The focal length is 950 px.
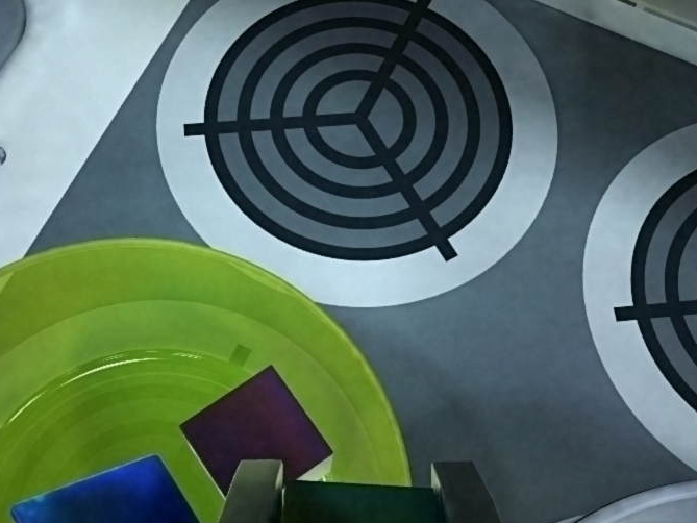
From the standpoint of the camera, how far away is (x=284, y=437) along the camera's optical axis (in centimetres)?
21.4

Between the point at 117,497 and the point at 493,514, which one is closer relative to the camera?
the point at 493,514

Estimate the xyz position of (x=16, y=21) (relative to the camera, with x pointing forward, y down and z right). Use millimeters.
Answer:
(283, -71, -98)

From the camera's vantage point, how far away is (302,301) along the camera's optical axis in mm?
208

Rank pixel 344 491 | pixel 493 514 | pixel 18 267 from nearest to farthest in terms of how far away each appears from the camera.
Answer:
pixel 493 514 → pixel 344 491 → pixel 18 267

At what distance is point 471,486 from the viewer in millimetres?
137

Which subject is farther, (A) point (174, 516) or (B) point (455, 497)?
(A) point (174, 516)

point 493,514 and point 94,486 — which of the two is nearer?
point 493,514

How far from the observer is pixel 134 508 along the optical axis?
8.61 inches

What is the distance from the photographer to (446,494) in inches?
5.22

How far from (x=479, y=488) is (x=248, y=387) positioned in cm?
9.3

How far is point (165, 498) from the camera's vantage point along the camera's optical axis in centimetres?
22.6

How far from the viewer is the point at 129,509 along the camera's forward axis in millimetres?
218

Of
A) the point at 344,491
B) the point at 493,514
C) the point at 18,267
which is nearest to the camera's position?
the point at 493,514

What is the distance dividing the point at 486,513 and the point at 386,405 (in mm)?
77

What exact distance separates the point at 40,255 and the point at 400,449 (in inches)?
3.48

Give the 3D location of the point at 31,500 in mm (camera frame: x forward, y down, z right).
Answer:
(203, 51, -67)

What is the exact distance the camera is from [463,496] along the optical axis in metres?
0.13

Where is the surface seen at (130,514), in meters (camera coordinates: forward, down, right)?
(0.217, 0.058, -0.050)

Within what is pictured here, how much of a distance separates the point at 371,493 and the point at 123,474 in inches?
3.73

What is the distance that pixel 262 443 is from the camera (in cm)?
21.3

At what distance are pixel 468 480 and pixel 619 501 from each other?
5.6 centimetres

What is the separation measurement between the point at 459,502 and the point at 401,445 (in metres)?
0.07
